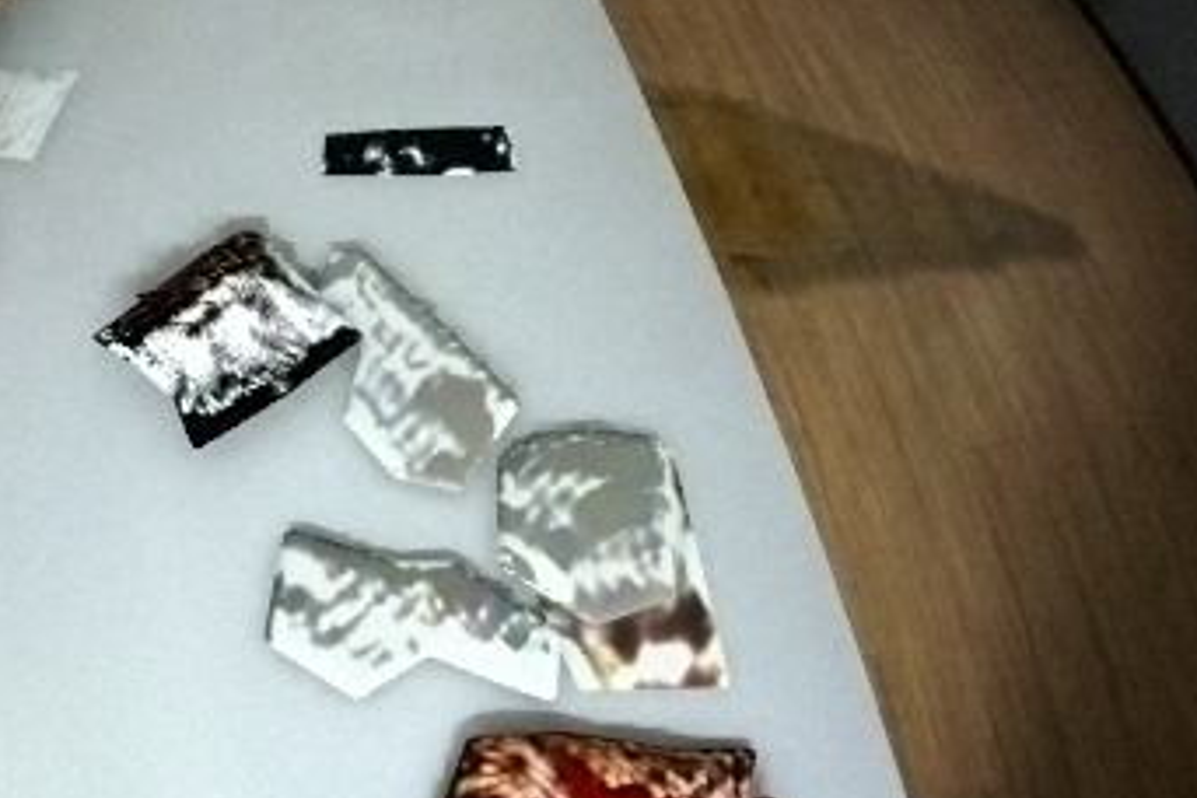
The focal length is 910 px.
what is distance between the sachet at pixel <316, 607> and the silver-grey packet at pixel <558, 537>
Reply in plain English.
The distance is about 11.1 cm.
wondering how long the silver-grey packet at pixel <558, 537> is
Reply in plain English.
That's around 12.4 cm.
